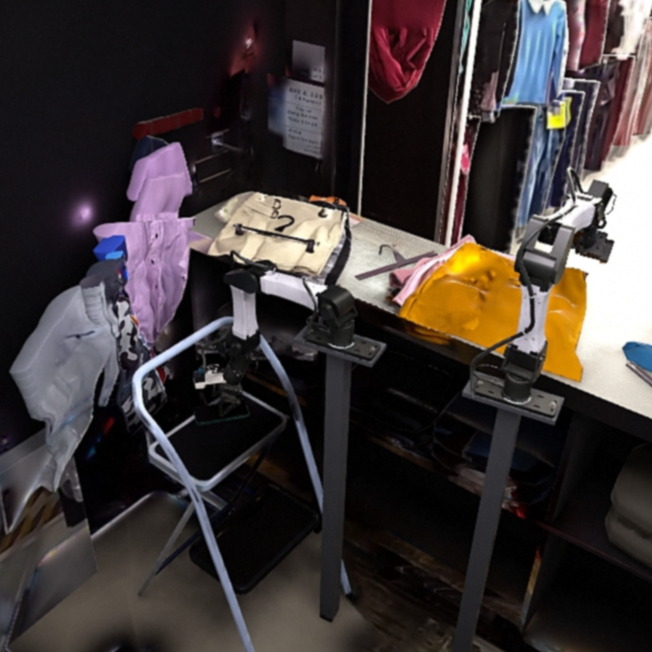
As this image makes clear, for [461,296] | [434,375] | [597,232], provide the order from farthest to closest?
[434,375], [461,296], [597,232]

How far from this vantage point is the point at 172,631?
103.74 inches

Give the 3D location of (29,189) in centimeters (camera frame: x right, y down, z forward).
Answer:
(-87.8, -40.5, 231.6)

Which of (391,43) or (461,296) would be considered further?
(391,43)

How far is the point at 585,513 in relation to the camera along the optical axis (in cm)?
227.7

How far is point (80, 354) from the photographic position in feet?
7.297

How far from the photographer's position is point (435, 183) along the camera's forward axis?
130.32 inches

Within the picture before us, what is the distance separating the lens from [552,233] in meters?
1.638

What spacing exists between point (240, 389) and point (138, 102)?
99.5cm

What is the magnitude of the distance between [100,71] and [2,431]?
47.04 inches

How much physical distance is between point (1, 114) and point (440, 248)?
135.0 centimetres

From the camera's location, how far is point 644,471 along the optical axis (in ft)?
7.071

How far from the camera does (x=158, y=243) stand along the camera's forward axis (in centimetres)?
245.9

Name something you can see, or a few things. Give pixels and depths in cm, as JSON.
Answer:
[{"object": "black garment", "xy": [345, 250], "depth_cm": 246.1}, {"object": "lilac garment", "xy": [150, 261], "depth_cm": 248.6}]

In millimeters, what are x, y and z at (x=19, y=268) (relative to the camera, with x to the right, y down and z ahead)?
(-935, -176, 2390)

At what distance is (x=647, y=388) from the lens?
1941mm

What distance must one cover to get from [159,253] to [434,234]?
138.0cm

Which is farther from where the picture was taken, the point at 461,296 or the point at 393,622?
the point at 393,622
